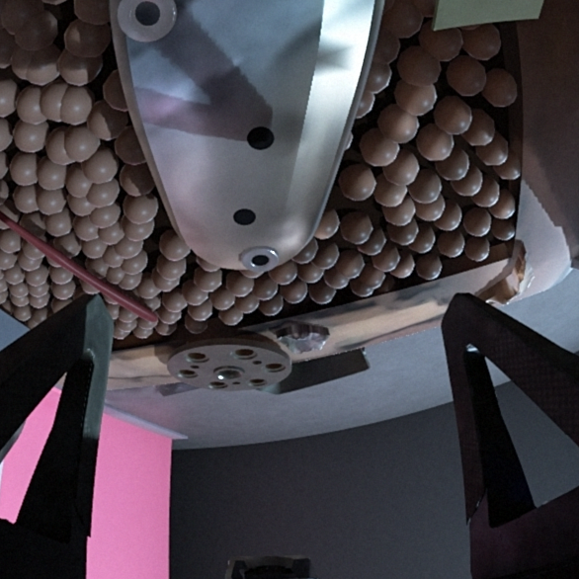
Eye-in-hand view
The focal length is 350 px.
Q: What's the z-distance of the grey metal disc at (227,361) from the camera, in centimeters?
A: ~29.6 cm
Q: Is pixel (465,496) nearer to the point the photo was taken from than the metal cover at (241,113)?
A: yes
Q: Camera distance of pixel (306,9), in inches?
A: ~2.8 in
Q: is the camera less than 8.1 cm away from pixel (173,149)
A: no
